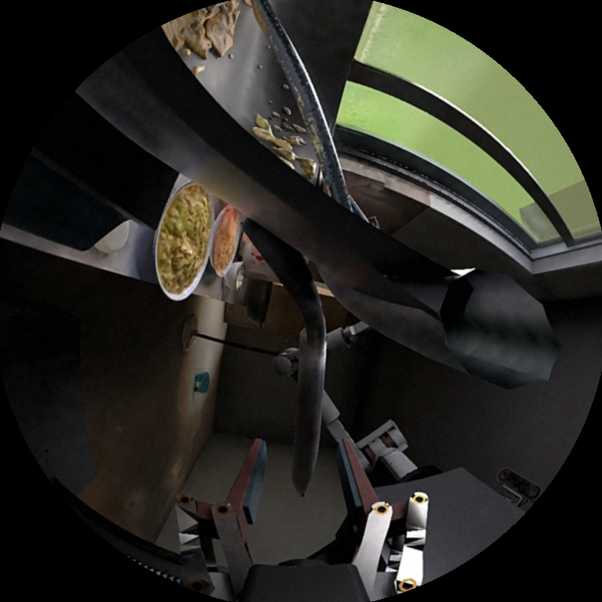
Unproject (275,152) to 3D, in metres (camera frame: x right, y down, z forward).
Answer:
(-0.021, -0.120, 0.143)

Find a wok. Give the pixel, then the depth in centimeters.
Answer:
[245,103], 12.2 centimeters

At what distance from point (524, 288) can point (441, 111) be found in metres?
1.336

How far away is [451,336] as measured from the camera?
0.69 inches

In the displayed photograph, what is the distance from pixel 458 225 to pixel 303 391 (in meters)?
0.845

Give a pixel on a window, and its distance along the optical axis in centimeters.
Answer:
[359,154], 54.8 centimeters

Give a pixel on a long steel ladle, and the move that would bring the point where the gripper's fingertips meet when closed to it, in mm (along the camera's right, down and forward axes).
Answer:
(328,155), offset (20, -213, 9)

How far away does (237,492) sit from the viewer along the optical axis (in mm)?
71

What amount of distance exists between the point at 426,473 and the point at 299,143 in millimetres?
603

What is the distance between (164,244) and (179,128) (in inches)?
10.47

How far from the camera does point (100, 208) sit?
0.258 feet

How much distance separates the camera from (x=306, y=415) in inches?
3.44

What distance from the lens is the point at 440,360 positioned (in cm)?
1.5

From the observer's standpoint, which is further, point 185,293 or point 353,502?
point 185,293

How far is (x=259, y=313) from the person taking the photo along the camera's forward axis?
1118mm

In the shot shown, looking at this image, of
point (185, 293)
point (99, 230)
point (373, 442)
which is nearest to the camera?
point (99, 230)

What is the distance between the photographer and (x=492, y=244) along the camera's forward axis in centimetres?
61.2

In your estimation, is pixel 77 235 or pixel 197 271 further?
pixel 197 271

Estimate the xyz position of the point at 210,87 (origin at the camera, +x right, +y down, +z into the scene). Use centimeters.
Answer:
(-6.2, -14.7, 8.3)

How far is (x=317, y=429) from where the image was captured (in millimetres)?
94
